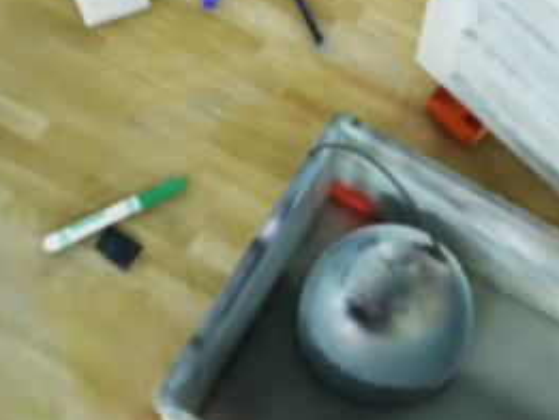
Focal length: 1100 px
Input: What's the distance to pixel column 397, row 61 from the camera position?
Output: 1.143 meters
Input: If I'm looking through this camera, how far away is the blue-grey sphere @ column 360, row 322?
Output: 0.926 meters
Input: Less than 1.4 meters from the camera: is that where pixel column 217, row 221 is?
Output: Yes
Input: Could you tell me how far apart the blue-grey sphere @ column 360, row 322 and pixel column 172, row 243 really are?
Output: 0.223 meters
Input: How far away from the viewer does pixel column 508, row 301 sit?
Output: 1.029 meters
